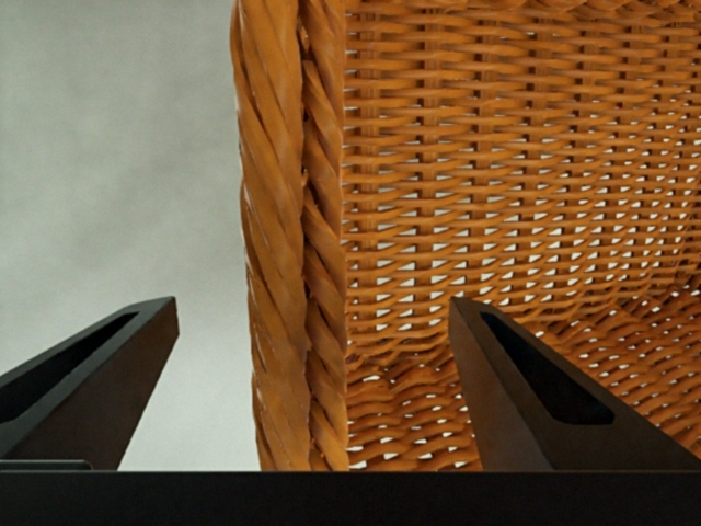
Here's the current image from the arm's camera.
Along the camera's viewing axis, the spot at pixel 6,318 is 10.7 inches out.
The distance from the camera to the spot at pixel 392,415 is 8.0 inches.
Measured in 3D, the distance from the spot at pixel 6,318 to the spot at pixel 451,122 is 8.5 inches.
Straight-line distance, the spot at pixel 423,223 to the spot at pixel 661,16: 5.0 inches.
